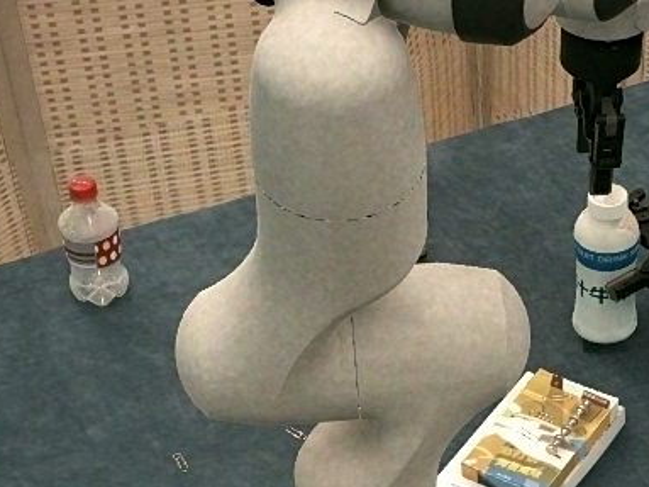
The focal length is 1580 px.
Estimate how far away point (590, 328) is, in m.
1.654
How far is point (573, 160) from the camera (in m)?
1.954
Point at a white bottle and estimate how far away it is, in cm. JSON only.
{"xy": [592, 235], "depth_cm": 157.7}
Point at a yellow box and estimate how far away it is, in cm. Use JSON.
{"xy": [497, 455], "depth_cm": 150.4}
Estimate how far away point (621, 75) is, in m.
1.431
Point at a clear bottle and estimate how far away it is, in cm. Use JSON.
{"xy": [92, 277], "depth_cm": 171.9}
